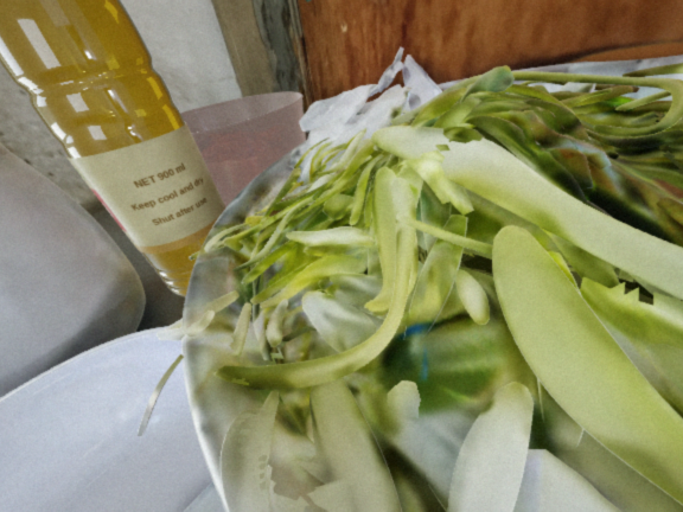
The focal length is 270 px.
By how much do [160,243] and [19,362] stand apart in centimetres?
10.7

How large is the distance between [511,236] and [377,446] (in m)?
0.065

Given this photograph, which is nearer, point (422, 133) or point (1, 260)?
point (422, 133)

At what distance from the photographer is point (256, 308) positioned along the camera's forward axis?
0.420 ft

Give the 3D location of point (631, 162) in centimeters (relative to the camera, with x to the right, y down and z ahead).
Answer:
(10.6, -3.4, 10.5)

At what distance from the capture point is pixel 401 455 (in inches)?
2.69

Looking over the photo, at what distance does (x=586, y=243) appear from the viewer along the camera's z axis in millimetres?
73

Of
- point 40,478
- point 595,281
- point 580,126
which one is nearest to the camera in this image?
point 595,281

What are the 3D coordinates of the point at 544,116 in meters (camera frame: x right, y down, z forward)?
(0.072, -0.050, 0.101)

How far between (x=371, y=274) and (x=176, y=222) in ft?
0.592

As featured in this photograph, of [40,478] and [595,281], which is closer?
[595,281]

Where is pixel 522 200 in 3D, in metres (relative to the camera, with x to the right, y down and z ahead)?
(0.050, -0.015, 0.078)

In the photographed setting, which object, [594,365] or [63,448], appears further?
[63,448]

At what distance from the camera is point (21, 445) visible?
13.7 cm

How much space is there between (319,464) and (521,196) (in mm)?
90

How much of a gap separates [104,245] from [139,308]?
2.47 inches

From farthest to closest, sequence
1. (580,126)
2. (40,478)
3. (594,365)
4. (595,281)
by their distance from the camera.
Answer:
(40,478) > (580,126) > (595,281) > (594,365)

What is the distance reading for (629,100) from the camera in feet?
0.431

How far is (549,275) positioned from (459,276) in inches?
0.97

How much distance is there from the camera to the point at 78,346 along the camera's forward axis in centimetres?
17.9

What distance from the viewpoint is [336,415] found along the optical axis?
7.3cm

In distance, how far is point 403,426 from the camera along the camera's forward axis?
72 mm

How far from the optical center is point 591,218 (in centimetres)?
7.4
